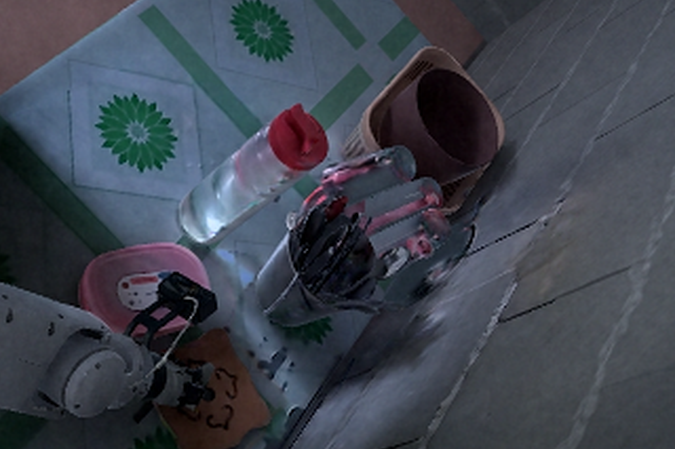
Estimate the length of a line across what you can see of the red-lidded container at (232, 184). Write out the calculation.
Actual span ≈ 7.5 cm
Endpoints: (217, 166), (255, 212)
Apparent span = √((255 − 217)² + (212 − 166)²) = 60 px
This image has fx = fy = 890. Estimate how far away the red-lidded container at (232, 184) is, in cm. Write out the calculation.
Depth = focal length × actual span ÷ apparent span = 890 × 7.5 ÷ 60 = 111.2 cm
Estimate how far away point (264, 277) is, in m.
1.203
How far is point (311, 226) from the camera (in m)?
1.114
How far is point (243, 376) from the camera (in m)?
1.166
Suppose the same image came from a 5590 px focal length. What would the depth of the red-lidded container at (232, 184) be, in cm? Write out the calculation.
Depth = focal length × actual span ÷ apparent span = 5590 × 7.5 ÷ 60 = 698.8 cm
